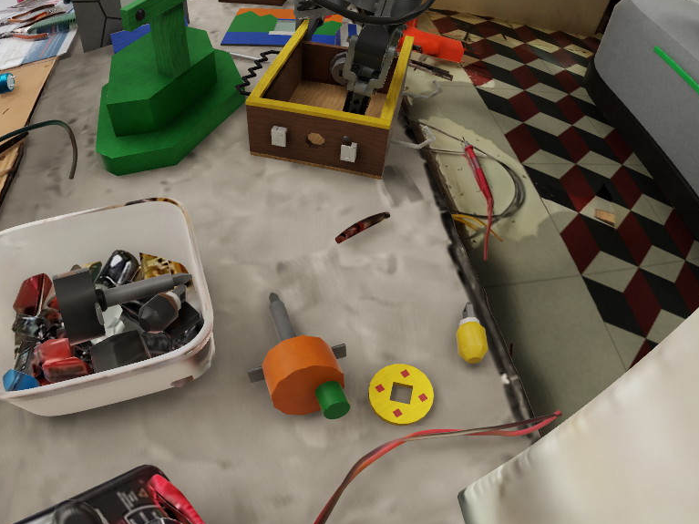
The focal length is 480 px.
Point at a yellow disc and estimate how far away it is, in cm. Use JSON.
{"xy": [420, 406], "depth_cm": 30.7}
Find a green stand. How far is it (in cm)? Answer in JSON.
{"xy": [173, 67], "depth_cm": 41.3}
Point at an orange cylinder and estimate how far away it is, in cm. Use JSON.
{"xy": [308, 366], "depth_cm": 26.9}
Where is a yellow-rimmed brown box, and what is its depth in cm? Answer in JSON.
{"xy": [286, 116], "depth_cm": 41.2}
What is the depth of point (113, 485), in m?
0.193
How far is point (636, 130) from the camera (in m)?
0.679
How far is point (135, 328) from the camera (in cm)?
30.7
